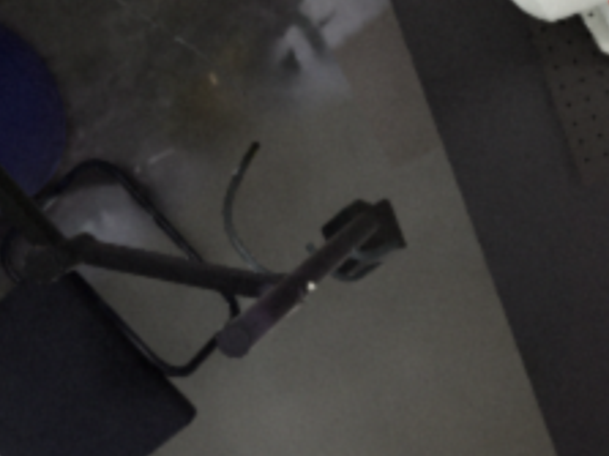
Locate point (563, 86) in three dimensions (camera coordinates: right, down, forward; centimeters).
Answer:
(33.4, -18.3, 109.9)

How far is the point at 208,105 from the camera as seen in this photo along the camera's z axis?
2.125m

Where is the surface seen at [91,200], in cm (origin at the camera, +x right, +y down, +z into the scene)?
(-51.1, -6.6, 228.8)

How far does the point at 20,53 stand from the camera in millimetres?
2155

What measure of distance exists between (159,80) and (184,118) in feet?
0.337

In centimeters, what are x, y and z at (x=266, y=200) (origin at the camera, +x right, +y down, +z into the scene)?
(-8.3, -6.5, 215.3)

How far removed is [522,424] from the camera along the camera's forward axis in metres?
2.128

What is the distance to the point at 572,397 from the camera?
1.235 m

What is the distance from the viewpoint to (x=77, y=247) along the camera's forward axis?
37.64 inches

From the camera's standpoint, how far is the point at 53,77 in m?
2.216

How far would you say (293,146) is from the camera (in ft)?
6.866

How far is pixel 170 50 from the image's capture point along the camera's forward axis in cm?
211.3

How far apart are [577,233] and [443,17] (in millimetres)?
340

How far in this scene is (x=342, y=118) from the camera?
203.9 cm
